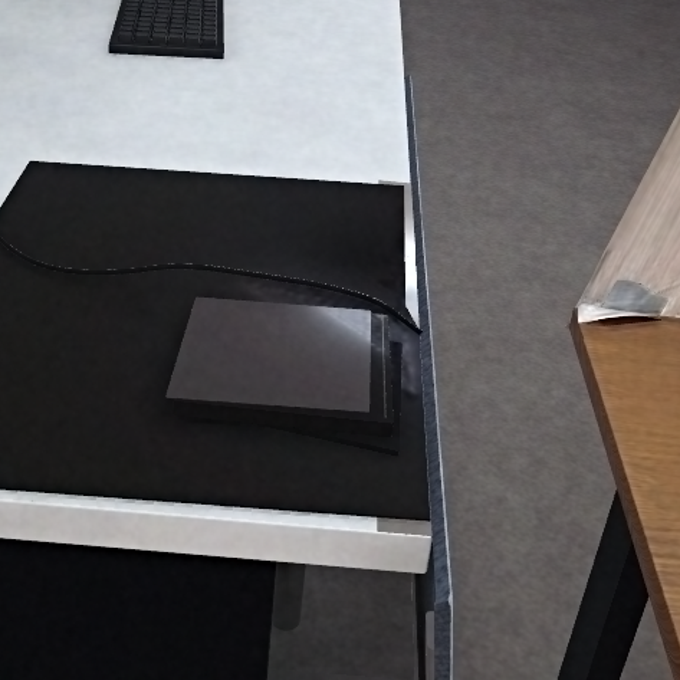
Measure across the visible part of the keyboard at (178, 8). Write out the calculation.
True size ≈ 13.0 cm
Opposite edges: (119, 6), (223, 11)
Size in the image = sqrt((223 - 119)^2 + (11 - 6)^2) = 104 px
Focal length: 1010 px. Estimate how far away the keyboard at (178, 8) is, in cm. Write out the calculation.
Distance from the camera = focal length * true size / size in the image = 1010 * 13.0 / 104 = 126.2 cm
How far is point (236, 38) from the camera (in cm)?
124.1
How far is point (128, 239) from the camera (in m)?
0.780
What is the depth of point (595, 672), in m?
0.805
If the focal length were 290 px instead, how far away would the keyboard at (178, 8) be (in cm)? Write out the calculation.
Distance from the camera = focal length * true size / size in the image = 290 * 13.0 / 104 = 36.2 cm
